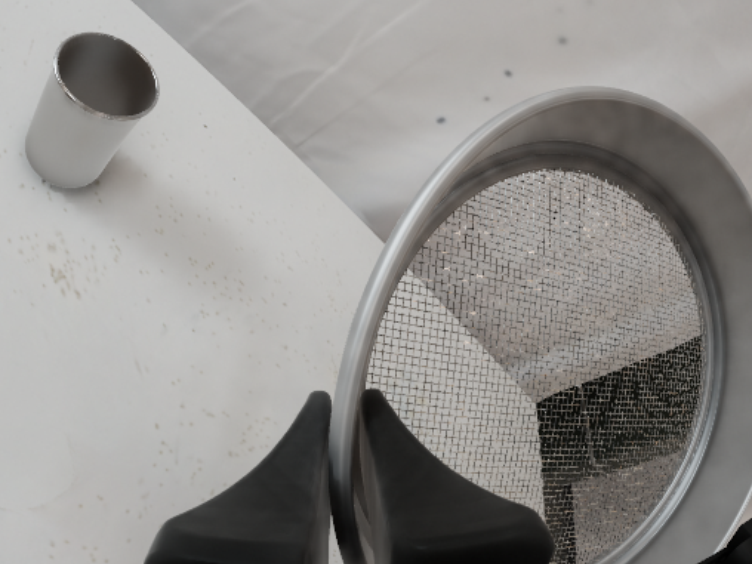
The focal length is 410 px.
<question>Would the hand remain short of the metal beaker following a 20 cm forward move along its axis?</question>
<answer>No.</answer>
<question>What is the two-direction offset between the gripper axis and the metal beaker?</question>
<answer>14 cm left, then 10 cm up.</answer>
